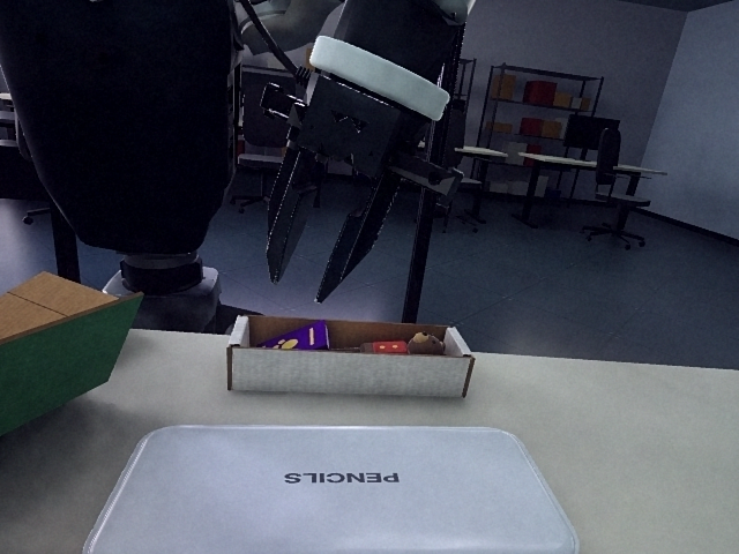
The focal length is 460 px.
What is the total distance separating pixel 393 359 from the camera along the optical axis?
330 mm

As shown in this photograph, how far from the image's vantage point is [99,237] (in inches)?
19.55

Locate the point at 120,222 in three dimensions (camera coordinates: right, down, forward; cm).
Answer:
(-26.4, -5.8, 48.4)

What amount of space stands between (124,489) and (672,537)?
0.921 ft

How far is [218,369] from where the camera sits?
350 millimetres

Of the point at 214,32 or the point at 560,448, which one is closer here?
the point at 560,448

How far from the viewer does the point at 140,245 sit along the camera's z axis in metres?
0.505

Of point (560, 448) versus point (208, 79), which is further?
point (208, 79)

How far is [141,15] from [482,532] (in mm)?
447

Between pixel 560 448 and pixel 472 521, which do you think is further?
pixel 560 448

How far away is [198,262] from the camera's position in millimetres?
581

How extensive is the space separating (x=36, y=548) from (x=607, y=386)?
0.404 metres

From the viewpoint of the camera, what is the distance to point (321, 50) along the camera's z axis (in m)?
0.183

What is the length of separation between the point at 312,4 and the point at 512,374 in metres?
0.358

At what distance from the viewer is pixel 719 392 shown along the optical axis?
0.407 meters

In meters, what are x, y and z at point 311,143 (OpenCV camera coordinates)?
(-0.024, -0.054, 0.186)

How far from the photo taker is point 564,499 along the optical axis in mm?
266
